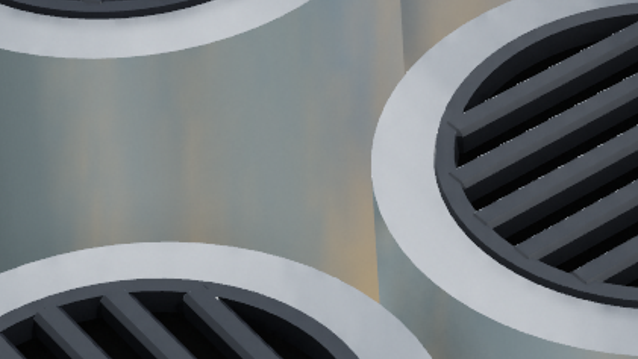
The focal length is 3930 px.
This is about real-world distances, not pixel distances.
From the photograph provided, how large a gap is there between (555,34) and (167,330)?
8.2cm

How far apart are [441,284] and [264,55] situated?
0.211 ft

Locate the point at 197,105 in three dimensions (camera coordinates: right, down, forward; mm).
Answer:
(-18, -11, 582)

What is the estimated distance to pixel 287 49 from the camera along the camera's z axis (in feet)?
1.92

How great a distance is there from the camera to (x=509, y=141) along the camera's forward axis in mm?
551

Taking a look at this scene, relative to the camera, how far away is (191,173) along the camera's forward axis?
23.22 inches

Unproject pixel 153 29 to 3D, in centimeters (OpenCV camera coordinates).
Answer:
(-2.4, -2.2, 57.8)

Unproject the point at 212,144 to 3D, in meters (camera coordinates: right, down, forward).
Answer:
(-0.016, -0.005, 0.587)

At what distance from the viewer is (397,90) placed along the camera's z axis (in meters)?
0.56

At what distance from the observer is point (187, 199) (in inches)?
23.34

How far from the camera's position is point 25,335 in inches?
20.84

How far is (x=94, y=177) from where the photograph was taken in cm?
58.9

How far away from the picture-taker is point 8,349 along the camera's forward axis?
0.52 meters

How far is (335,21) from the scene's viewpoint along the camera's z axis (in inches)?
23.20

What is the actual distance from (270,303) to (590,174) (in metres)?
0.05
